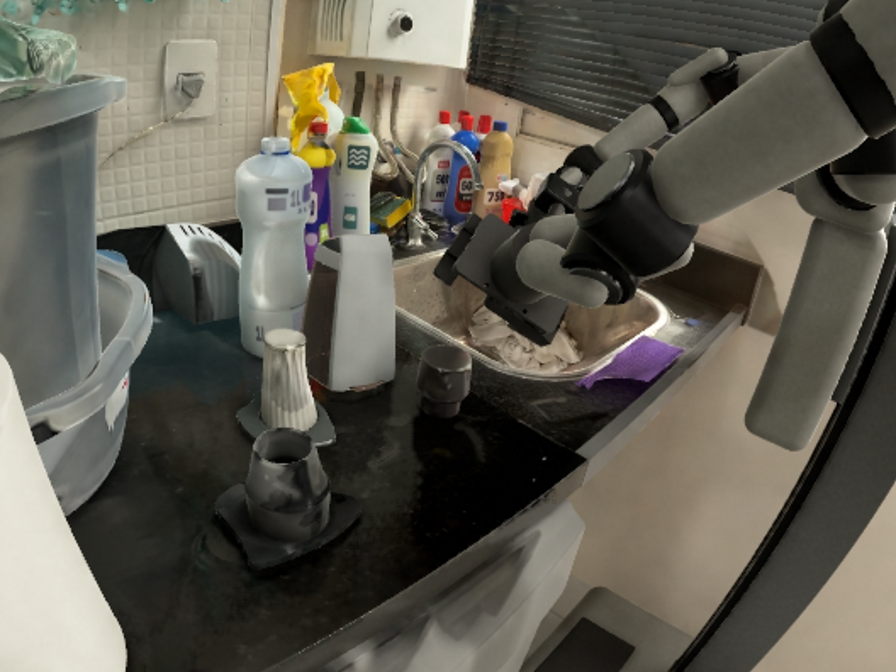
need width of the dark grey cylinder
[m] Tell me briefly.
Width-wise, the dark grey cylinder comes in at 0.055 m.
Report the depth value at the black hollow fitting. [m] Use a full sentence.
The camera is separated from the black hollow fitting by 0.355 m.
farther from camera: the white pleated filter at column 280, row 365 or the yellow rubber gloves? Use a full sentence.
Of the white pleated filter at column 280, row 365 and the yellow rubber gloves, the more distant from the viewpoint is the yellow rubber gloves.
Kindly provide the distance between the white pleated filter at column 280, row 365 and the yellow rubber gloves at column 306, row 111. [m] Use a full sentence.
The Euclidean distance from the white pleated filter at column 280, row 365 to the yellow rubber gloves at column 306, row 111 measures 0.470 m.
